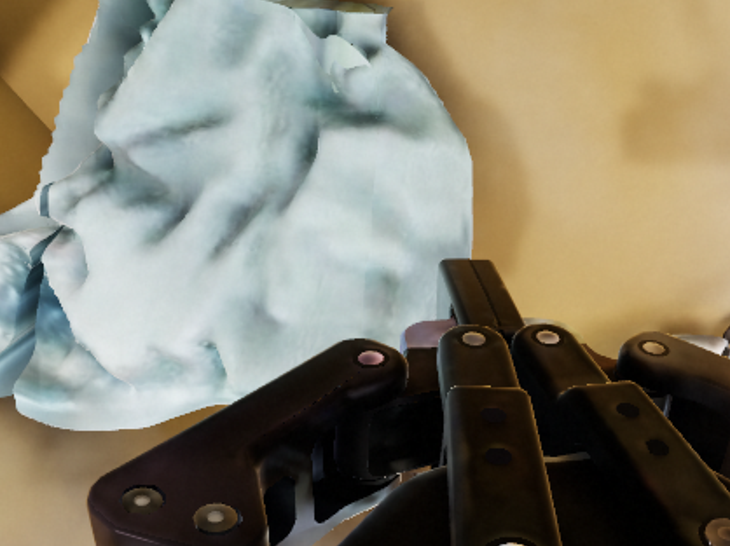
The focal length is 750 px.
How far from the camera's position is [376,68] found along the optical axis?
8.52 inches

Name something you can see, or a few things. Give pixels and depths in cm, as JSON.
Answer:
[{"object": "light blue cloth", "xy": [290, 231], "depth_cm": 21.6}]

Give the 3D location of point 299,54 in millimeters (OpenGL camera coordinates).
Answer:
(-19, 64, -213)

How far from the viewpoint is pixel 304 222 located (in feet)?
0.712

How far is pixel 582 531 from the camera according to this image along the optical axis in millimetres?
87

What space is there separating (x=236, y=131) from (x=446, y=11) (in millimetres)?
84

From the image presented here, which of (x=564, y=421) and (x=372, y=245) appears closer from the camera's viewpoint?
(x=564, y=421)

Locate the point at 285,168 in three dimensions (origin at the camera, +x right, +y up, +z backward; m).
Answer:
(-0.023, 0.031, -0.219)

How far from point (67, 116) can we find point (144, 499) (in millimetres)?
170

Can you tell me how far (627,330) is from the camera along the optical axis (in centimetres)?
35.9

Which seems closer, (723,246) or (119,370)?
(119,370)

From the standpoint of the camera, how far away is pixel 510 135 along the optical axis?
0.266m

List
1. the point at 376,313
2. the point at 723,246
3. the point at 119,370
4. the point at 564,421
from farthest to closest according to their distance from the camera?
1. the point at 723,246
2. the point at 376,313
3. the point at 119,370
4. the point at 564,421

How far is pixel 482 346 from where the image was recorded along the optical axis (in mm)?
127

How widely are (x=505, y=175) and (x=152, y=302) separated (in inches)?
5.51

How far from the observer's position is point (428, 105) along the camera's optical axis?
229 mm

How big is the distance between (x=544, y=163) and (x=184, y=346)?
0.150 meters

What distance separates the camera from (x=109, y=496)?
0.088 meters
